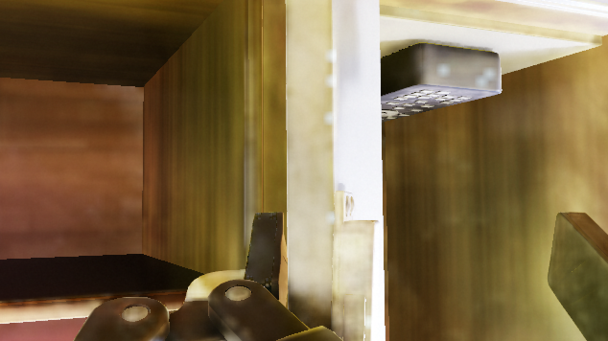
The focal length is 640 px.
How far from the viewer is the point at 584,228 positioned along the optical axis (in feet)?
0.500

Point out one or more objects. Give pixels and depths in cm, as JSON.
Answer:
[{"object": "remote control", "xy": [447, 77], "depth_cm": 33.6}]

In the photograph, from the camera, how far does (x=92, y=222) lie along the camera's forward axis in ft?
1.508

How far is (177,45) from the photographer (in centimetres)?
36.3

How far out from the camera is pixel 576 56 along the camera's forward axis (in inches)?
14.50

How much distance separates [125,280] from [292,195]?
0.588 feet

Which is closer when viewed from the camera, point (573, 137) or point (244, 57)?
point (244, 57)

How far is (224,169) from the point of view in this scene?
0.917ft

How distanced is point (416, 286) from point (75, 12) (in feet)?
1.091

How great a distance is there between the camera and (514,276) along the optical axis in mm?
411

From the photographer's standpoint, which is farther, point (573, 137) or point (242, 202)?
point (573, 137)

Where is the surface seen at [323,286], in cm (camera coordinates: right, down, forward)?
(0.4, 2.3, 12.5)

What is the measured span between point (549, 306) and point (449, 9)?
7.60 inches

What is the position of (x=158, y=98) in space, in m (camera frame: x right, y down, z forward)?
(-0.096, -0.048, 0.422)

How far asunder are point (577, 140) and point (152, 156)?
27.1 cm

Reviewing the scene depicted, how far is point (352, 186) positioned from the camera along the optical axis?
0.520ft

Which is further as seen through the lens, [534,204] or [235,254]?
[534,204]

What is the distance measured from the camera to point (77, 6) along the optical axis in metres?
0.293
